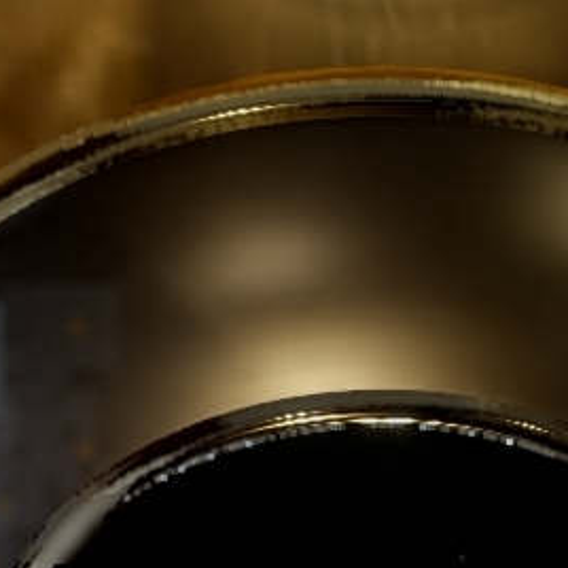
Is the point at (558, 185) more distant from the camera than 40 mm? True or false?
true
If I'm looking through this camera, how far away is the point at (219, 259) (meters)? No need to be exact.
0.08
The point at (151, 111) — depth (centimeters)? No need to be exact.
8
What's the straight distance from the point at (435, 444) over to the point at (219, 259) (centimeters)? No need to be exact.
2
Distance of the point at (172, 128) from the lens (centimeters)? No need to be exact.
8
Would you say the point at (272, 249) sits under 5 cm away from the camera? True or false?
false
